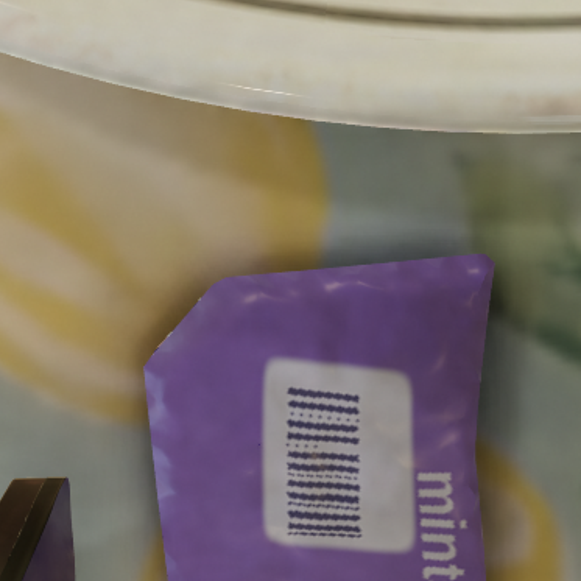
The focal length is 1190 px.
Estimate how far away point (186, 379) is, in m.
0.185
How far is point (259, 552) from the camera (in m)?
0.190
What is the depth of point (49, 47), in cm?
11.0
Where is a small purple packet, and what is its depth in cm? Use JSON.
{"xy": [377, 363], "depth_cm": 18.3}
